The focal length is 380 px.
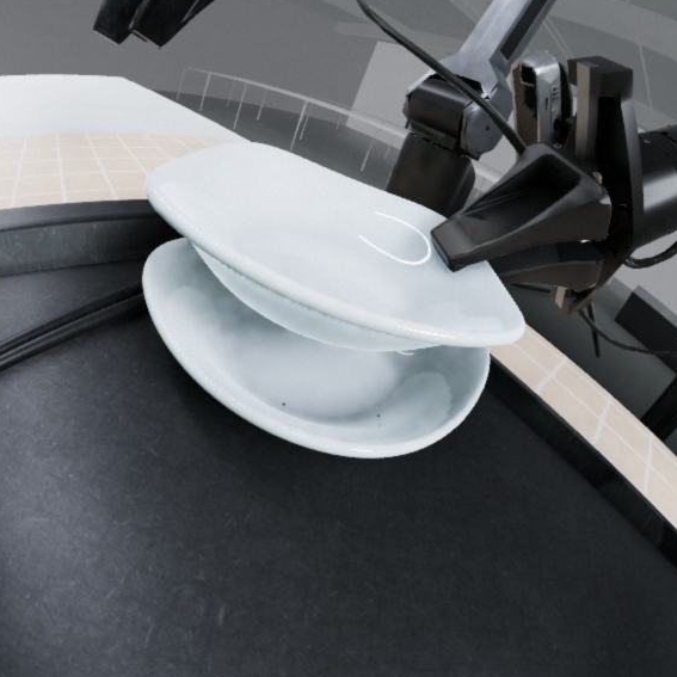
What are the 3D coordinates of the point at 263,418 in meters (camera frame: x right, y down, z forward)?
(-0.017, 0.018, 0.086)

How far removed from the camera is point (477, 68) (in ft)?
0.925

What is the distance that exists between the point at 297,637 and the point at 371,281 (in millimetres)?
124

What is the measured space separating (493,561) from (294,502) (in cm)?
6.8

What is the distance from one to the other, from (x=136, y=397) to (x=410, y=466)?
9.6 centimetres

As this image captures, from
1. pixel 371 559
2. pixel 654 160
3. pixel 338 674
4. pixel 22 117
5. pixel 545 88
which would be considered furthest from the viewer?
pixel 22 117

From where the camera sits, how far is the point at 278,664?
0.065m

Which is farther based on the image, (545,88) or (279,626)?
(545,88)

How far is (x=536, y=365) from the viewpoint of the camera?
23.4 cm

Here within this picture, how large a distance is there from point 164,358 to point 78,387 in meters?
0.034

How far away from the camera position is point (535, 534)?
11.7cm

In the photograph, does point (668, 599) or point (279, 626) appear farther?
point (668, 599)

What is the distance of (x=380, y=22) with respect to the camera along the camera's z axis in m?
0.167

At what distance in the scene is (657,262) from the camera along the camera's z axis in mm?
171

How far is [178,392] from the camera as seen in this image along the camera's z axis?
0.396 ft

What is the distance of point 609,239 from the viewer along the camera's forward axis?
15.0 cm

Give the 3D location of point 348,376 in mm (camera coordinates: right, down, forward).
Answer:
(4, 15, 151)
